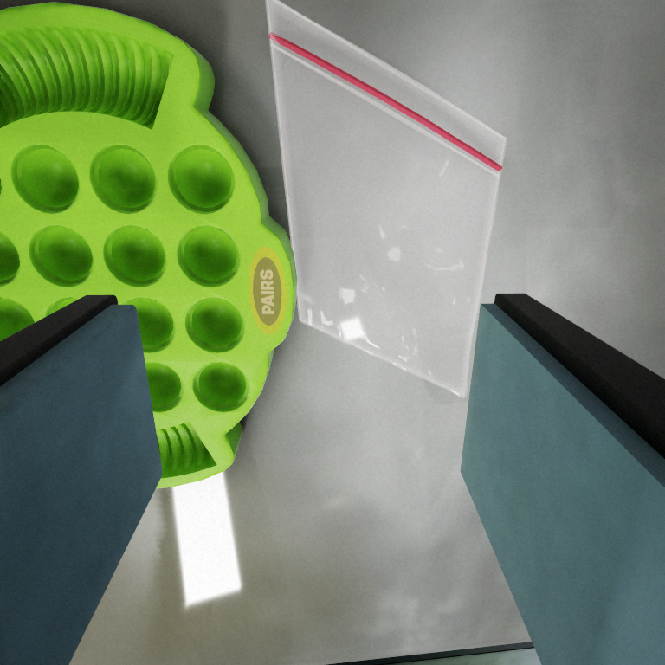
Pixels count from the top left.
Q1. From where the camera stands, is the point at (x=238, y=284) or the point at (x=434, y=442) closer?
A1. The point at (x=238, y=284)

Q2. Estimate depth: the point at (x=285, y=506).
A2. 19.3 cm

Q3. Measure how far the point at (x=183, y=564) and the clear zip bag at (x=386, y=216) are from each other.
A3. 16.8 cm

